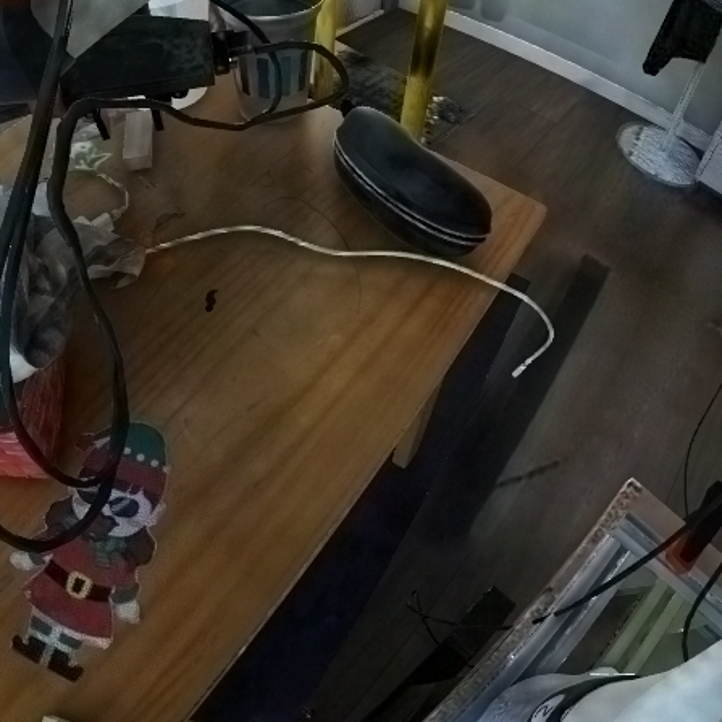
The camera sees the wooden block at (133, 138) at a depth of 49 cm.
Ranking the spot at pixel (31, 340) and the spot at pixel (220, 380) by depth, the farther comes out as the spot at pixel (220, 380).
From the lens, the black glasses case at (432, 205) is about 41 cm away.
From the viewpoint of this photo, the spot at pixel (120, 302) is 41 cm away.
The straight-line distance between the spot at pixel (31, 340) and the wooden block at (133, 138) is 29 cm.
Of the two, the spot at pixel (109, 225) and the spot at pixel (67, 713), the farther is the spot at pixel (109, 225).
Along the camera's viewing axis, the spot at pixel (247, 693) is 73 cm out.
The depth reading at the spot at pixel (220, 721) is 71 cm.
